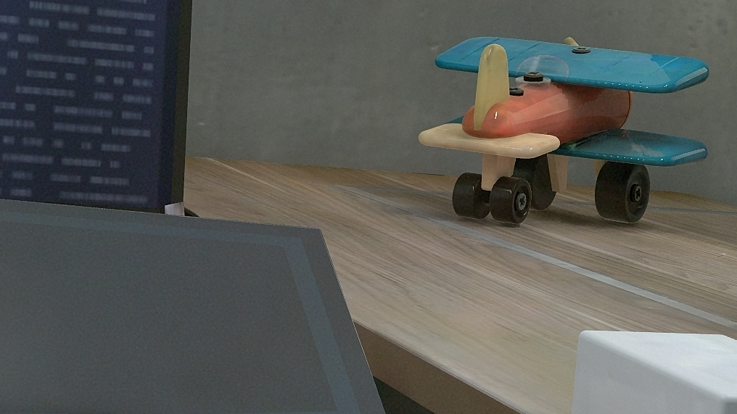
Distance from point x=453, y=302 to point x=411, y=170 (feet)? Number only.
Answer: 3.3
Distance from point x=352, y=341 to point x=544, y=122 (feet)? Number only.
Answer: 2.7
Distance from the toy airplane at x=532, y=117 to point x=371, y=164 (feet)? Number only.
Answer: 1.6
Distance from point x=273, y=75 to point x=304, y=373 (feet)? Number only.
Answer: 4.1
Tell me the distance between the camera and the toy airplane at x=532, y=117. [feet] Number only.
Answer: 6.0
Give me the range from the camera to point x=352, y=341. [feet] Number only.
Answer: 3.5
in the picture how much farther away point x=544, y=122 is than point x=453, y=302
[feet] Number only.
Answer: 1.7
